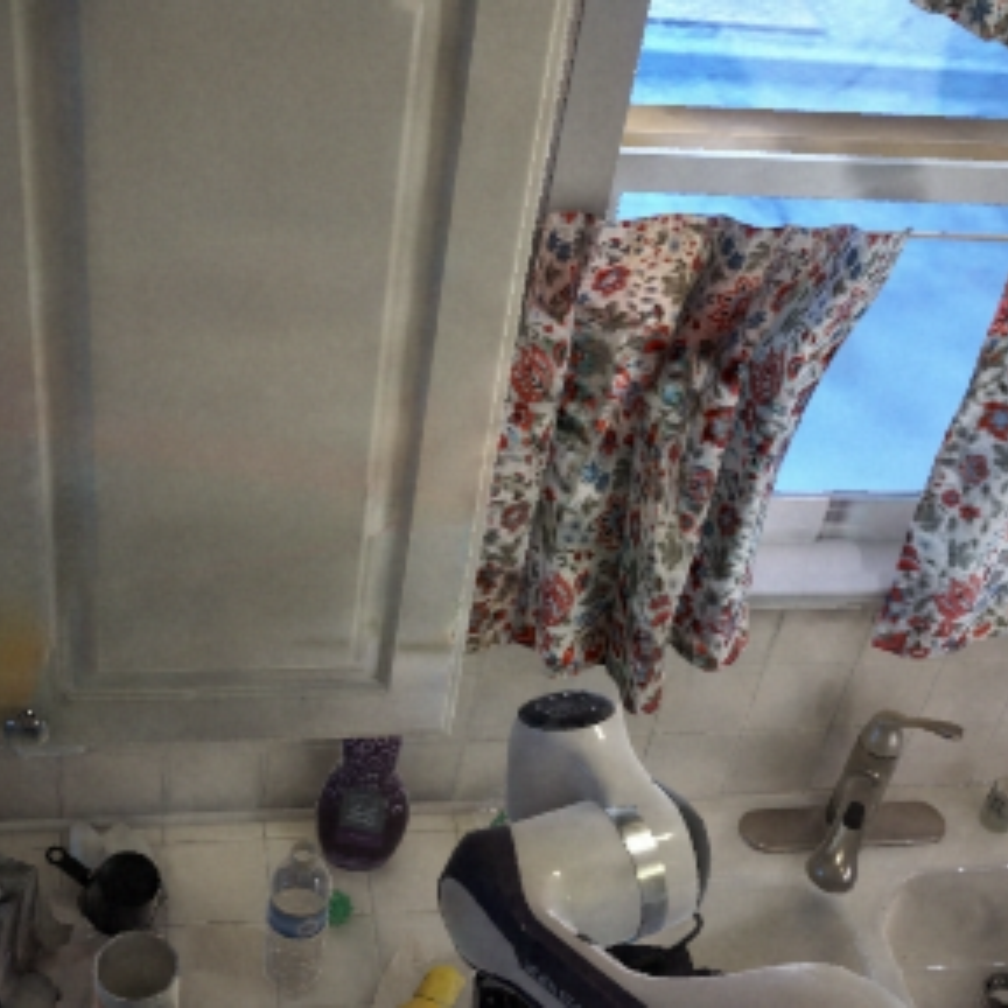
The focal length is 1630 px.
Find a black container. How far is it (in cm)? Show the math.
Pixel: (113, 908)
Edges: (100, 930), (103, 861)
Apparent size = √((103 - 100)² + (930 - 861)²) = 69 px
Physical size ≈ 7.6 cm
Depth = focal length × physical size / apparent size = 1630 × 7.6 / 69 = 179.5 cm
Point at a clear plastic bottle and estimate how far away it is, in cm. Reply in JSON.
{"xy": [306, 911], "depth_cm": 161.2}
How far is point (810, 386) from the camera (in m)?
1.558
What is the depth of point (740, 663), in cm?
183.7
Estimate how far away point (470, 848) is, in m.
1.051
